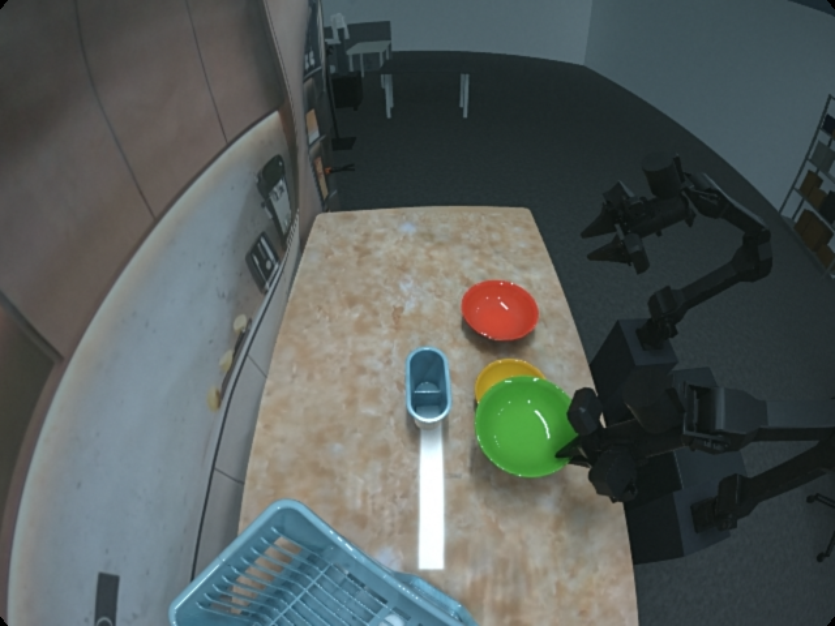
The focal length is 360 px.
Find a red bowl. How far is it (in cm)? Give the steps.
Location: (508, 301)
Endpoints: (461, 310), (538, 310)
Size in pixels = 538 − 461 = 77 px
Real size ≈ 17.2 cm
Distance from the camera = focal length × real size ÷ size in pixels = 360 × 17.2 ÷ 77 = 80.4 cm
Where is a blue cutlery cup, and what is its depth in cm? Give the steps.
Location: (428, 360)
Endpoints: (428, 346), (428, 430)
Size in pixels = 430 − 346 = 84 px
Real size ≈ 15.1 cm
Distance from the camera = focal length × real size ÷ size in pixels = 360 × 15.1 ÷ 84 = 64.7 cm
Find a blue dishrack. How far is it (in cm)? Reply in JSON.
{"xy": [330, 581], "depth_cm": 41.5}
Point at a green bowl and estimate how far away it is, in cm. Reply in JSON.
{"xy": [526, 404], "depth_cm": 57.1}
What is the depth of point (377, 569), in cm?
34.4
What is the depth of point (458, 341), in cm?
77.2
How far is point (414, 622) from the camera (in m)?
0.375
